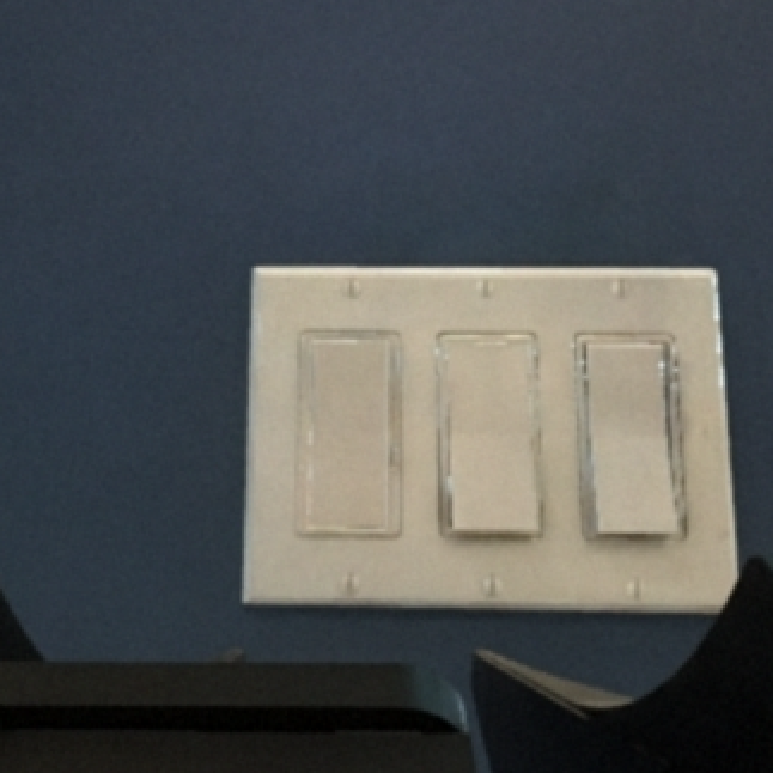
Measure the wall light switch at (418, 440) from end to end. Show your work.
Physical size ≈ 15.9 cm
Edges: (246, 440), (727, 440)
Apparent size = 727 − 246 = 481 px
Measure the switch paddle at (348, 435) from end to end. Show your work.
Physical size ≈ 6.1 cm
Edges: (348, 340), (348, 528)
Apparent size = 528 − 340 = 188 px
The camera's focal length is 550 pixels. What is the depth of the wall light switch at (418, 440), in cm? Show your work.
Distance = focal length × physical size / apparent size = 550 × 15.9 / 481 = 18.2 cm
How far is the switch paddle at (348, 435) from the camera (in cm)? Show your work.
Distance = focal length × physical size / apparent size = 550 × 6.1 / 188 = 17.8 cm
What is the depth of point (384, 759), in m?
0.032
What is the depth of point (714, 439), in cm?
18.2
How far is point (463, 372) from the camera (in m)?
0.185
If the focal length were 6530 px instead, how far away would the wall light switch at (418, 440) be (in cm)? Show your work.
Distance = focal length × physical size / apparent size = 6530 × 15.9 / 481 = 215.9 cm
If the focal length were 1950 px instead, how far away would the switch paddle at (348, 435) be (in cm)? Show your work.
Distance = focal length × physical size / apparent size = 1950 × 6.1 / 188 = 63.3 cm
